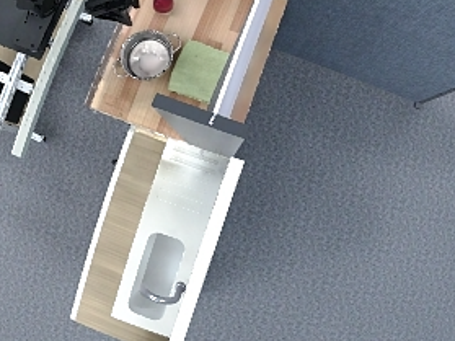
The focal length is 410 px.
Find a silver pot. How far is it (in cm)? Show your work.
Position in the image: (145, 53)
Edges: (120, 51), (172, 58)
Size in the image = √((172 − 120)² + (58 − 51)²) = 52 px
Real size ≈ 10.1 cm
Depth = focal length × real size / size in the image = 410 × 10.1 / 52 = 79.6 cm
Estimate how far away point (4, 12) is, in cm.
73.4
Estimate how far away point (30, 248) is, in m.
1.216
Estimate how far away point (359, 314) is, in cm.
132.1
